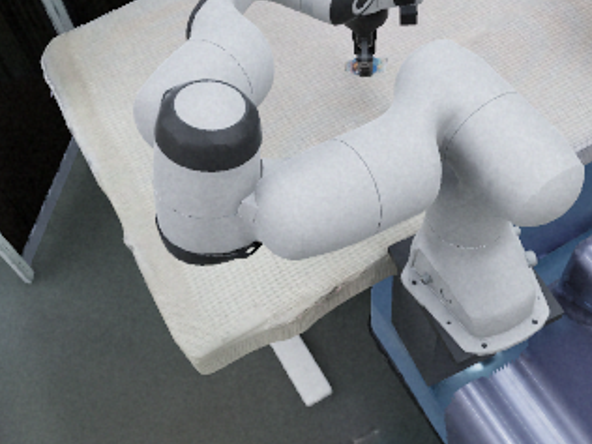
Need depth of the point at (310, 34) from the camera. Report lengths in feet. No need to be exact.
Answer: 5ft, roughly.
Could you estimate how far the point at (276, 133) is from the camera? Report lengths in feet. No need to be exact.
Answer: Around 5ft.
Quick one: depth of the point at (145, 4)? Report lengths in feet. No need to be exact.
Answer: 5ft, roughly.
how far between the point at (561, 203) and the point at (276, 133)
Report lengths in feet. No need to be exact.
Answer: About 2ft, straight-line.
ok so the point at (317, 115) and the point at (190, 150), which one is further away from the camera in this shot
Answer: The more distant is the point at (317, 115).
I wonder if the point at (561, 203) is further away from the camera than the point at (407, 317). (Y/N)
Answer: N
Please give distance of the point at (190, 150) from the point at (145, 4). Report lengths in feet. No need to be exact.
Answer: It's about 3ft.
